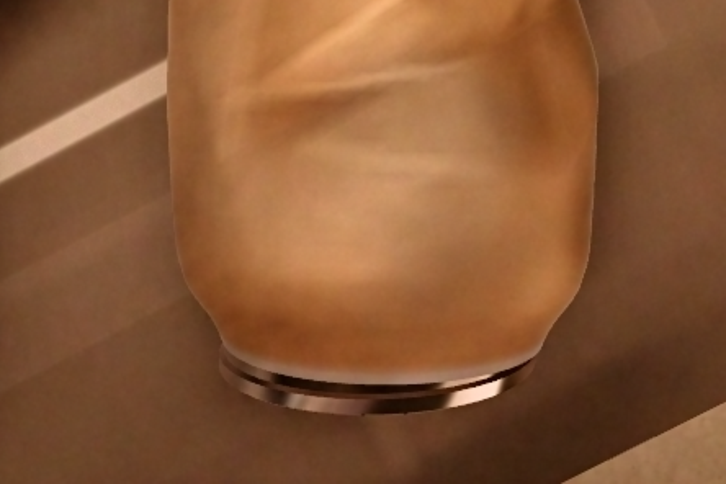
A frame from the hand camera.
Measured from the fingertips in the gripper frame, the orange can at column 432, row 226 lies 0.1 centimetres to the right, 0.7 centimetres down and 0.6 centimetres forward.
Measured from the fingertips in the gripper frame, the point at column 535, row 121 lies 1.5 centimetres to the right, 0.1 centimetres up and 2.1 centimetres forward.
